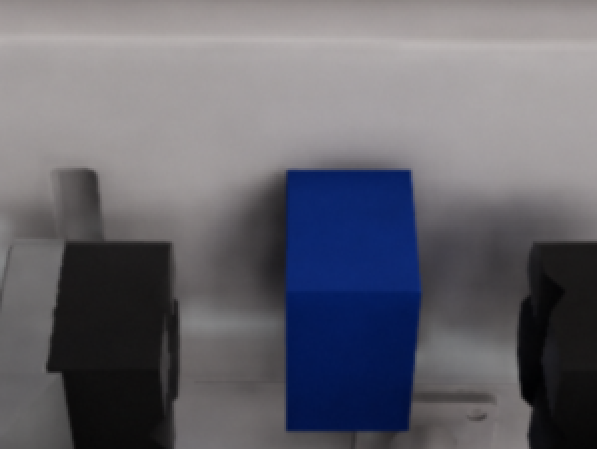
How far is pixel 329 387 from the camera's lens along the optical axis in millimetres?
141

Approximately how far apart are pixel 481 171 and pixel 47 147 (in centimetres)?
4.3

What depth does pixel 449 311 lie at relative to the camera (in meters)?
0.158

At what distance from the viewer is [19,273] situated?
12.7 cm

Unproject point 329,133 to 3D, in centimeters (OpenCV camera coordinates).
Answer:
(0.3, -0.9, 14.0)

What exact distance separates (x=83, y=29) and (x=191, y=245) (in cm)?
2.8

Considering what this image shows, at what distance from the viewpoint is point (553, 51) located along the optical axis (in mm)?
133

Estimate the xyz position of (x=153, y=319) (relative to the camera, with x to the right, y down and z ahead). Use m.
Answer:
(-0.012, 0.008, 0.124)

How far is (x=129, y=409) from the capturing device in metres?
0.123

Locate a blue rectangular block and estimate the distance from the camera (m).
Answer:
[349,355], 0.137 m

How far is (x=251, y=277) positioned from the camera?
154 millimetres

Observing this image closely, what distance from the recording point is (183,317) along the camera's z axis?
0.159 m

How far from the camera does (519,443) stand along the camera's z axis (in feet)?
0.620
